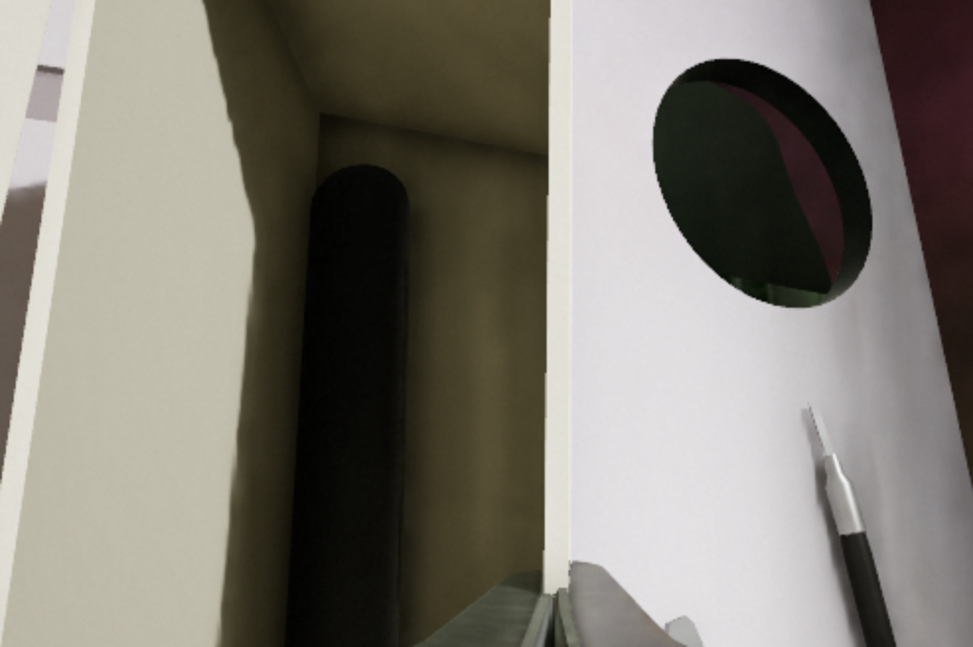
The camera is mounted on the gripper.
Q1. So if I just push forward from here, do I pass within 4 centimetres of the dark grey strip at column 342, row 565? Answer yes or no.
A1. No

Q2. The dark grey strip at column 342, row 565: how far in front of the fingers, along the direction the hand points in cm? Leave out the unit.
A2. 6.9

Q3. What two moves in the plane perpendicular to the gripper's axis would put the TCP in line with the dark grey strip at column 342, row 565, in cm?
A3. 4.3 left; 3.5 down

